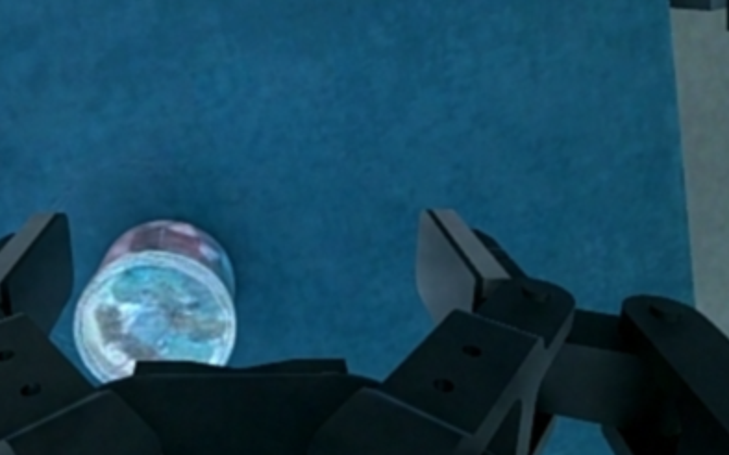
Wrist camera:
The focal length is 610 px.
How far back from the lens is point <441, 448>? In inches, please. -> The depth is 2.6 in.
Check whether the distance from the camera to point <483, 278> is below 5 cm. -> No
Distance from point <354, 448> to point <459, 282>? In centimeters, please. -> About 6.6 cm, straight-line.
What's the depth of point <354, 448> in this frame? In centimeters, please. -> I'd estimate 6.5 cm.
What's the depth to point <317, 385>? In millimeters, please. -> The camera is 87 mm from point <317, 385>.
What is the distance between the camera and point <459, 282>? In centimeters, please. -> Close to 12.8 cm.
